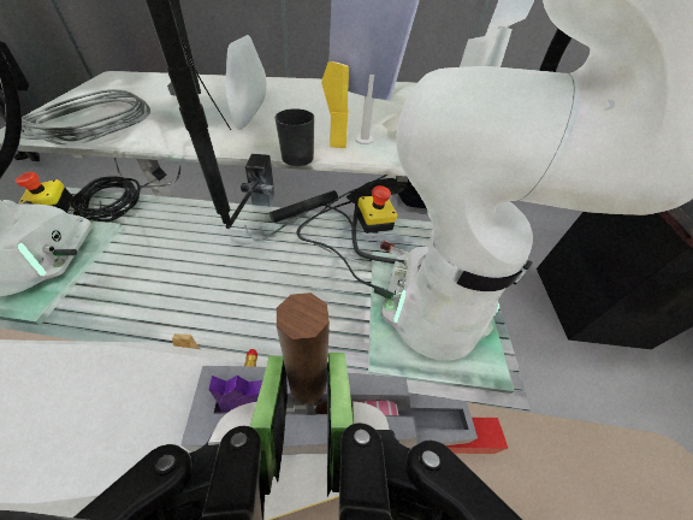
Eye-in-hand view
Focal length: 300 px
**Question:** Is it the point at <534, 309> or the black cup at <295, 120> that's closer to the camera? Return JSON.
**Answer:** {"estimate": "black cup at <295, 120>"}

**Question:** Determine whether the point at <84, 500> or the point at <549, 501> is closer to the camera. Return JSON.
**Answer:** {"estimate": "point at <84, 500>"}

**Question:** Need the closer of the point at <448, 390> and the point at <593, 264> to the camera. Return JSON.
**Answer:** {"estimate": "point at <448, 390>"}

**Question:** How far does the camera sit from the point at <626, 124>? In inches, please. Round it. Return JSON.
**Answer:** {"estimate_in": 9}

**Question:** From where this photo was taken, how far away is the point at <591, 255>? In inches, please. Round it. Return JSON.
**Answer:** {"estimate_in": 54}

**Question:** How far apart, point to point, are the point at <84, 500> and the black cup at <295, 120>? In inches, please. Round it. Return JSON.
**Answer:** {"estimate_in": 29}

